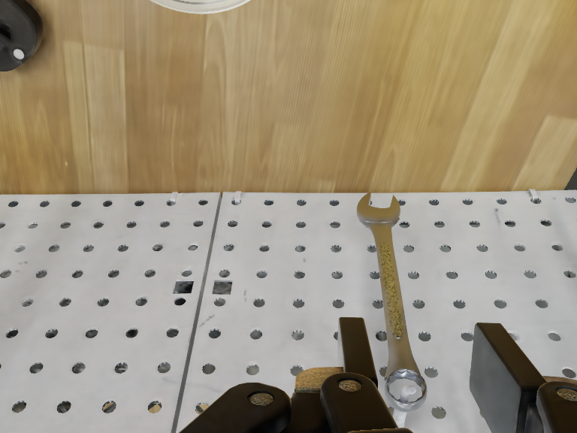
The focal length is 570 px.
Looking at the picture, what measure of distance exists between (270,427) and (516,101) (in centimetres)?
35.5

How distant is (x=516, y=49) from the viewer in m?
0.38

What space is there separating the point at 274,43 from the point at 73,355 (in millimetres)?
233

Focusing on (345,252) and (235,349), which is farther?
(345,252)

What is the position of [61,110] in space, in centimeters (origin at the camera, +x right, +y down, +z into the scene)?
(-16.4, -7.7, 41.6)

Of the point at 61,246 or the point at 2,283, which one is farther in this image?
the point at 61,246

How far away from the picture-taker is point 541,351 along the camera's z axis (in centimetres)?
33.2

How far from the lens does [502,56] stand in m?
0.38

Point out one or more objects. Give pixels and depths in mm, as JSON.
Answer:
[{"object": "spanner", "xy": [374, 222], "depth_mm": 368}]

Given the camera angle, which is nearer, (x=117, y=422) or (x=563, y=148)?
(x=117, y=422)

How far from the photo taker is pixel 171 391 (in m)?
0.32

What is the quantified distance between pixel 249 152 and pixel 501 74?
0.609 ft

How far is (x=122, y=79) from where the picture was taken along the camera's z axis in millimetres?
400

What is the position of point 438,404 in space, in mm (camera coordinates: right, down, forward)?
(81, 101, 309)

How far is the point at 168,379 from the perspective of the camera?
0.32 meters

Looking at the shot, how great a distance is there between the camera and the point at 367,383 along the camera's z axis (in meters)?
0.12

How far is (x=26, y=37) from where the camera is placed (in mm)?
370

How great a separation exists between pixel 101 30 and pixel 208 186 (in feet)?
0.45
